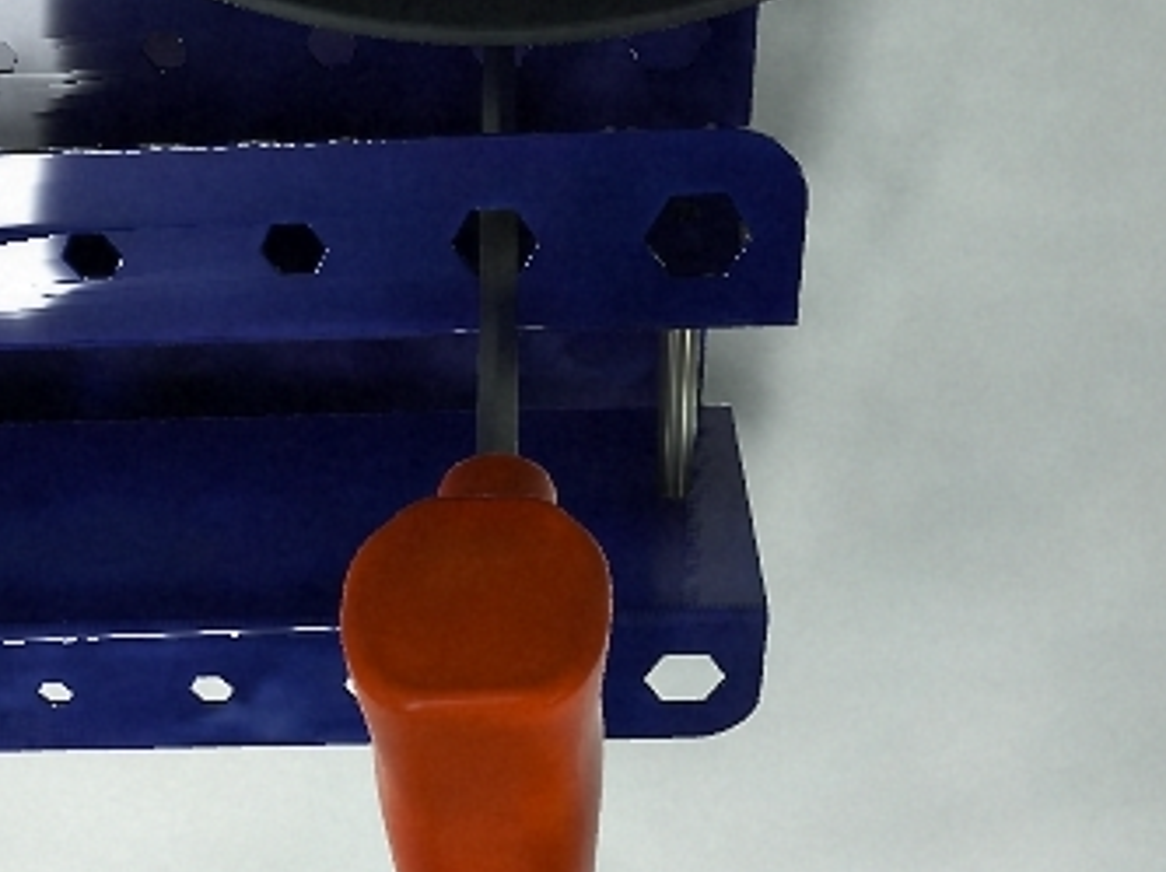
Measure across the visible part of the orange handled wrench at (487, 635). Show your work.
Actual size ≈ 1.9 cm
Endpoints: (340, 628), (608, 642)
Size in pixels = √((608 − 340)² + (642 − 628)²) = 268 px
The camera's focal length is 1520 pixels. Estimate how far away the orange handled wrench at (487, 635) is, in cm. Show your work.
Distance = focal length × actual size / size in pixels = 1520 × 1.9 / 268 = 10.8 cm
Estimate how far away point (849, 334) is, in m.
0.266
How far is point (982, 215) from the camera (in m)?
0.250
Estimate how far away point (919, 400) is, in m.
0.275
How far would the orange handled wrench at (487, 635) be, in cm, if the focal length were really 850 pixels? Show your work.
Distance = focal length × actual size / size in pixels = 850 × 1.9 / 268 = 6.0 cm
